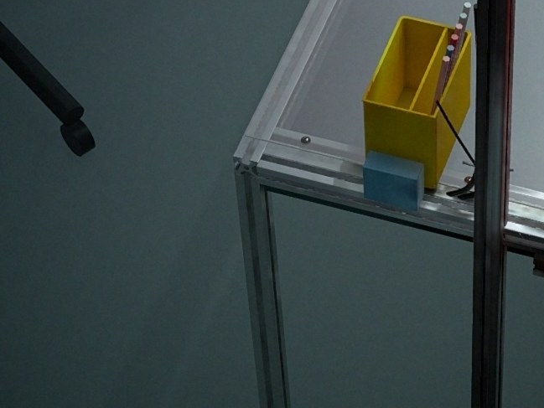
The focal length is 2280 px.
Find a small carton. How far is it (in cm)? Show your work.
Location: (377, 181)
Edges: (363, 173), (424, 188)
Size in the image = sqrt((424 - 363)^2 + (188 - 173)^2) = 63 px
Physical size: about 6.8 cm
Distance from the camera = focal length * physical size / size in the image = 2280 * 6.8 / 63 = 246.1 cm
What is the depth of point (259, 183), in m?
2.481
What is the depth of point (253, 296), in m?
2.645
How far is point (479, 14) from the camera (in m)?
2.135
